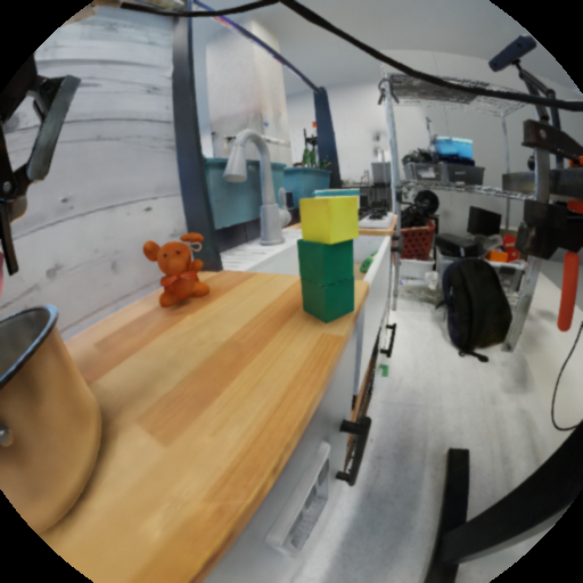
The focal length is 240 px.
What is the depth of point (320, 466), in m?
0.167
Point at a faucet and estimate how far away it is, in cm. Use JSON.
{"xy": [237, 154], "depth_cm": 32.3}
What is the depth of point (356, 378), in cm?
28.6
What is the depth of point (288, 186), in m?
0.640
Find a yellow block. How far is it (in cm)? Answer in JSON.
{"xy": [339, 223], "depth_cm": 14.9}
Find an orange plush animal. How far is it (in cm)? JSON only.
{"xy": [174, 260], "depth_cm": 20.8}
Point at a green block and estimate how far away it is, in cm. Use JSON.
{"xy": [319, 308], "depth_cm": 17.4}
